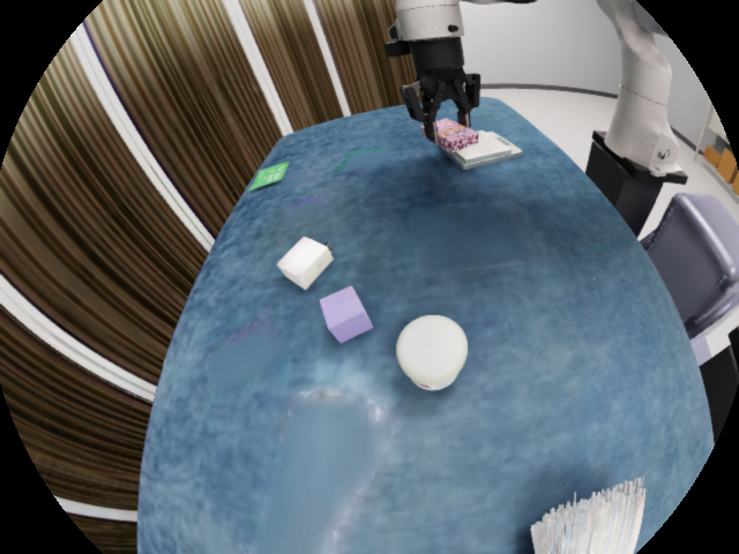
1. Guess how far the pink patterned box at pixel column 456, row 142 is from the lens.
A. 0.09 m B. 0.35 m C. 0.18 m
B
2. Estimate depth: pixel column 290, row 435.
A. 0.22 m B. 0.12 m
A
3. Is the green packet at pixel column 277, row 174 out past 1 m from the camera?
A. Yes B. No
B
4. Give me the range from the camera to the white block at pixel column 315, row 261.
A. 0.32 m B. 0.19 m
A
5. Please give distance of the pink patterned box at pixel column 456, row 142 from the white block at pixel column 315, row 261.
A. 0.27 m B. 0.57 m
A
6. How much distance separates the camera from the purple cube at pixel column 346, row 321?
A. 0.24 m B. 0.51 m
A
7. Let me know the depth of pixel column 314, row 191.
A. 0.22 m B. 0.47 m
B
